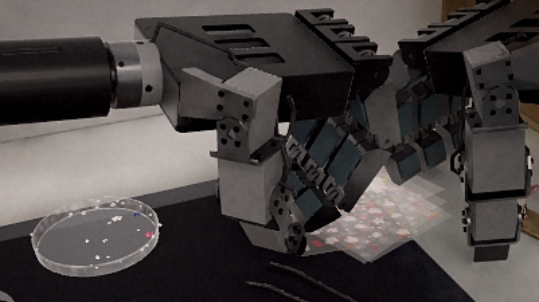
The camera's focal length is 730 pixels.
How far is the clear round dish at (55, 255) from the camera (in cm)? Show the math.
True size ≈ 10.1 cm
Opposite edges: (35, 250), (158, 222)
Apparent size = sqrt((158 - 35)^2 + (250 - 222)^2) = 126 px
Distance from the camera = focal length * true size / apparent size = 730 * 10.1 / 126 = 58.5 cm
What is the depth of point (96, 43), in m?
0.44
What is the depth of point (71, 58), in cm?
42.6
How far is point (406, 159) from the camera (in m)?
0.63
